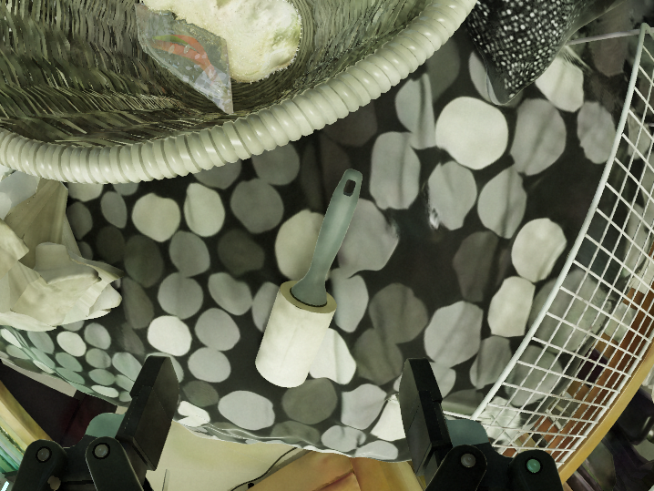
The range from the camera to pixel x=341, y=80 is 0.098 m.
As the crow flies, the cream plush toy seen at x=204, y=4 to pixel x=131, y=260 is 0.270 m.
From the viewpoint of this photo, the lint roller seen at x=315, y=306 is 0.352 m away.
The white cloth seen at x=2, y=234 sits 0.181 m from the camera.
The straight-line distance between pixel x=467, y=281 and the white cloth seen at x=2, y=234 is 0.490 m.
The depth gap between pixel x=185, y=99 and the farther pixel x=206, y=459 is 1.130 m.
